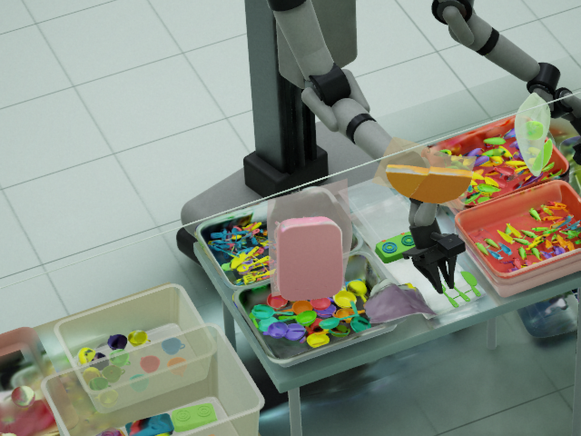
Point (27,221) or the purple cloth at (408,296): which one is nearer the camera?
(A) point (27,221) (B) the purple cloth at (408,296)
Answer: (B)
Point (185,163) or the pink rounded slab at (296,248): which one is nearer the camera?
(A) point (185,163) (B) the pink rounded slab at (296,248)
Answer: (B)
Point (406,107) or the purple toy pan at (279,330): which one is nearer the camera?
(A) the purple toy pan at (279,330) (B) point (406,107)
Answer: (A)
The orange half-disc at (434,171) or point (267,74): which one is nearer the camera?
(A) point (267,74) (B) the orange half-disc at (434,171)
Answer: (B)
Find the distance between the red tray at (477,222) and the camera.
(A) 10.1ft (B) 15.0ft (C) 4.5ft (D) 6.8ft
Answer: (B)
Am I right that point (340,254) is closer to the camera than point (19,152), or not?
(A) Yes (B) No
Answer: (A)
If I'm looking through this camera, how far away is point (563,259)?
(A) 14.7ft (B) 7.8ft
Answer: (A)
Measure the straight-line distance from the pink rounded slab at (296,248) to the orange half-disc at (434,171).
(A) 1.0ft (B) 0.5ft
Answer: (A)
